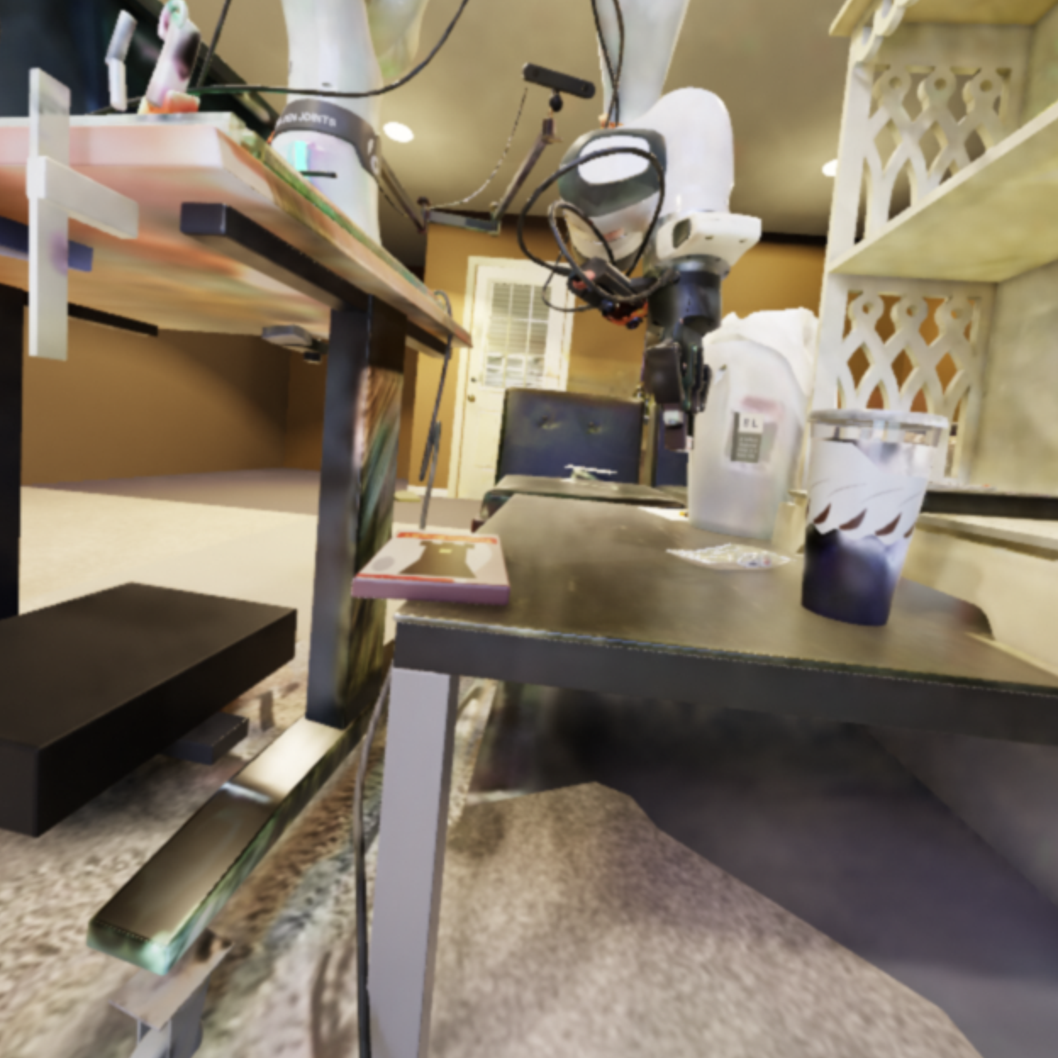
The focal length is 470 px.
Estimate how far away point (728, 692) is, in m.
0.286
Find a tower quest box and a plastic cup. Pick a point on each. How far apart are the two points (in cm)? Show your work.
Tower quest box: at (423, 573), depth ≈ 33.0 cm
Plastic cup: at (879, 494), depth ≈ 33.7 cm
Difference in the image plane ≈ 33.0 cm
Depth difference = 33.7 − 33.0 = 0.7 cm
Distance = √(difference in the image plane² + depth difference²) = √(33.0² + 0.7²) = 33.0 cm
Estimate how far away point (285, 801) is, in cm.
48.0
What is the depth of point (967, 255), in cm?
56.7
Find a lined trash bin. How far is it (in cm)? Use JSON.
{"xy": [777, 328], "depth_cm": 66.4}
